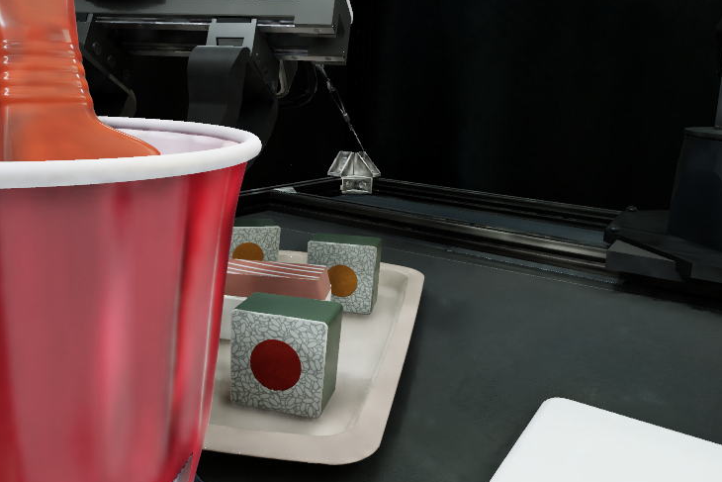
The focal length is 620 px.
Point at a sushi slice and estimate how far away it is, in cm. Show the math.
Pixel: (276, 349)
Opposite edges: (276, 411), (290, 295)
Size in the image = √((290 − 276)² + (411 − 295)²) = 117 px
Actual size ≈ 4.2 cm
Distance from the camera = focal length × actual size / size in the image = 620 × 4.2 / 117 = 22.3 cm
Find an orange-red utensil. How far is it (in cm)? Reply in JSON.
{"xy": [23, 5], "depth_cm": 17.3}
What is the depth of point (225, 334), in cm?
28.7
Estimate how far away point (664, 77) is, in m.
0.620
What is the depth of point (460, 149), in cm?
72.8
